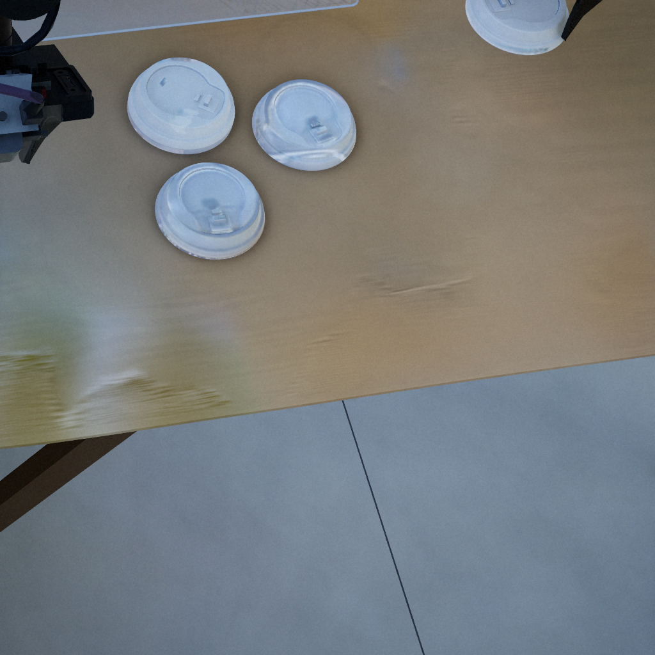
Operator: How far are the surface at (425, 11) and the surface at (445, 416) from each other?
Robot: About 0.62 meters, straight-line.
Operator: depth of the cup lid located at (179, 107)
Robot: It's 1.34 meters away.
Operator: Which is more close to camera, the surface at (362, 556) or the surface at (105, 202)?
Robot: Looks like the surface at (105, 202).
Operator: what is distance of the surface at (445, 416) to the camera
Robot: 1.97 meters.
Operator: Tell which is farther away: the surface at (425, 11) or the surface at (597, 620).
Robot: My answer is the surface at (597, 620).
